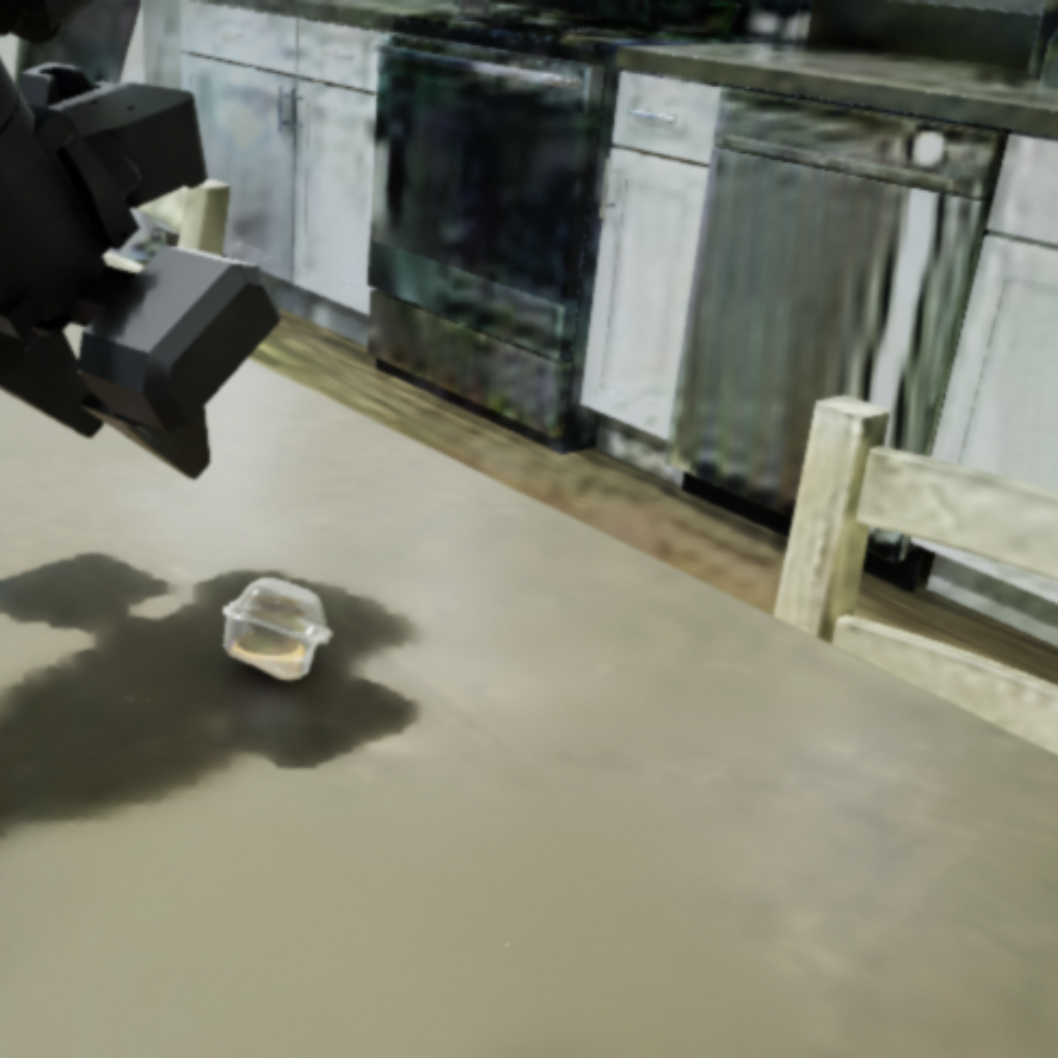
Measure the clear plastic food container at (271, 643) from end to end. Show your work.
Physical span ≈ 3.9 cm
Edge pixels: (229, 604), (316, 644)
Span in pixels = √((316 − 229)² + (644 − 604)²) = 96 px
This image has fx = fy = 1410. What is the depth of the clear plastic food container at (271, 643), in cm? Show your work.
Distance = focal length × physical span / span in pixels = 1410 × 3.9 / 96 = 57.3 cm
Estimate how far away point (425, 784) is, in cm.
51.2
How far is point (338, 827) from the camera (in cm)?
48.6
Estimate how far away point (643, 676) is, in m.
0.59
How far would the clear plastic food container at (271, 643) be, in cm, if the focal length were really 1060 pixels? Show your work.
Distance = focal length × physical span / span in pixels = 1060 × 3.9 / 96 = 43.1 cm
